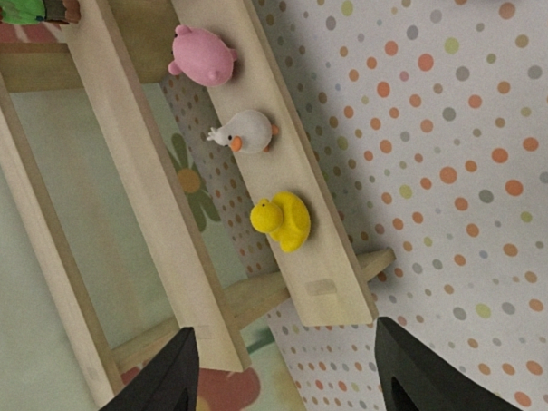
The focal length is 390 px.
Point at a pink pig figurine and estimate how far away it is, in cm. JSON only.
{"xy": [193, 54], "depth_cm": 24.2}
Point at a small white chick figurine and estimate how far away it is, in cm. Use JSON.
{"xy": [236, 134], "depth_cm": 23.7}
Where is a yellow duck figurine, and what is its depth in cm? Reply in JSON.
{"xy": [267, 216], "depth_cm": 23.4}
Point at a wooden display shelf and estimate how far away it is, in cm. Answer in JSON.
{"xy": [114, 53], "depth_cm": 25.6}
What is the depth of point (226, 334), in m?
0.25
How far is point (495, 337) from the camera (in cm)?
24.4
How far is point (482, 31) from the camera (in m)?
0.20
